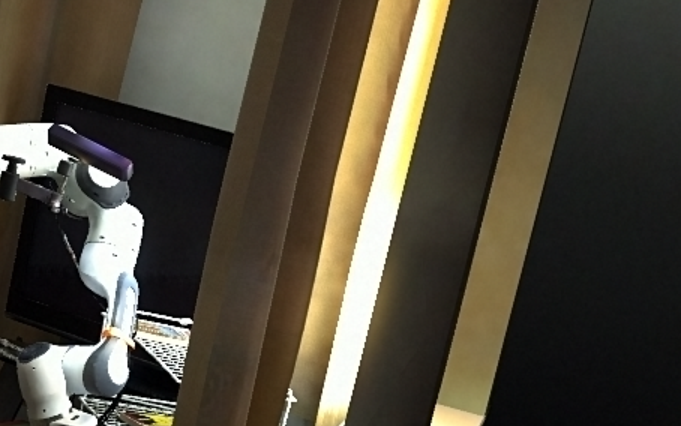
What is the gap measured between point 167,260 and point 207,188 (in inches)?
8.55

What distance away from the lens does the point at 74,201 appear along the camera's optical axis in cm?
420.7

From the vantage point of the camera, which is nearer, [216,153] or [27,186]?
[27,186]

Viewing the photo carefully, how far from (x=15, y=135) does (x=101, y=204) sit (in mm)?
220

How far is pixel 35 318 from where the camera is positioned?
17.616ft

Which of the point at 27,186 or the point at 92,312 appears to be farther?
the point at 92,312

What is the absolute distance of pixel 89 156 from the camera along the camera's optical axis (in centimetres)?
371.4

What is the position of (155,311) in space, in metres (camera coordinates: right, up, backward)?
(-0.465, -0.246, -5.178)

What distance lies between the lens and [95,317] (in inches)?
207.75

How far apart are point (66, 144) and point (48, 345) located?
492 mm

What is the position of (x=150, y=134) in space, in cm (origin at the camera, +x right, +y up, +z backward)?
(-47.7, 19.8, -518.9)

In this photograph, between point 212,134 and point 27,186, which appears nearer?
point 27,186

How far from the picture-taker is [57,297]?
534.1 cm

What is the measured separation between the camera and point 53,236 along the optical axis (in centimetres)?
535.0

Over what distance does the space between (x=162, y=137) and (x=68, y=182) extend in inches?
38.85

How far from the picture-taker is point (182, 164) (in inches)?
202.27

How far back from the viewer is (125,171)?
3.695m
